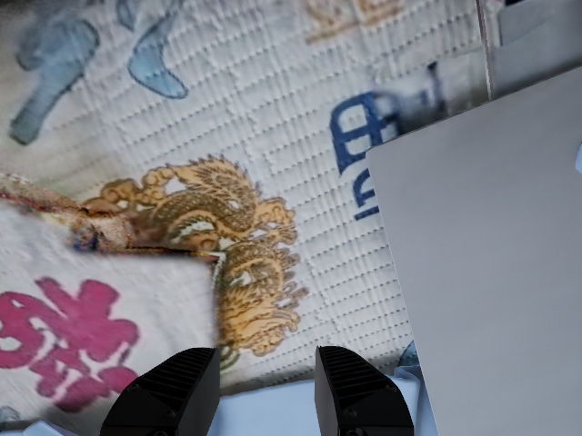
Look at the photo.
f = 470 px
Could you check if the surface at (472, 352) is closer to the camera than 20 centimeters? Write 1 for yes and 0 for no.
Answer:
0
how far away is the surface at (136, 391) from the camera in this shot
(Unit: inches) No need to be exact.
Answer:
I'd estimate 6 inches.
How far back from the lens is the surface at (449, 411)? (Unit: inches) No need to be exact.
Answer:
Close to 13 inches.
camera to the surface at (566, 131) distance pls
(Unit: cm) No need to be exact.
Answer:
The surface at (566, 131) sits about 24 centimeters away.
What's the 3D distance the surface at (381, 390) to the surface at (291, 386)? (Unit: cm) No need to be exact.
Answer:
~18 centimeters
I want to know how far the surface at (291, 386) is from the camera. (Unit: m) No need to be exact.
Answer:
0.32 meters.
